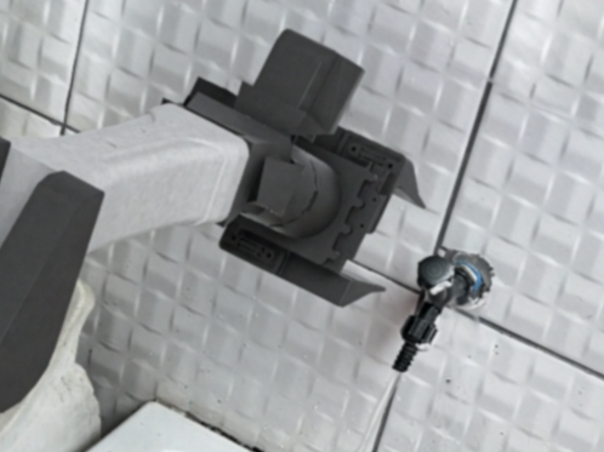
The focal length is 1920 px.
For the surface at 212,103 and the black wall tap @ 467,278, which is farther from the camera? The black wall tap @ 467,278
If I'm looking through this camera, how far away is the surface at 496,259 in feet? ~5.0 feet
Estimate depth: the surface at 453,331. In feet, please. ~5.2 feet
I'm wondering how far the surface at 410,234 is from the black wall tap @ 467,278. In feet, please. ~0.2 feet
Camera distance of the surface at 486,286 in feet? ~5.0 feet
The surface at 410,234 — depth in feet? ~5.1 feet
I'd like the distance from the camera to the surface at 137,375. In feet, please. ~5.7 feet
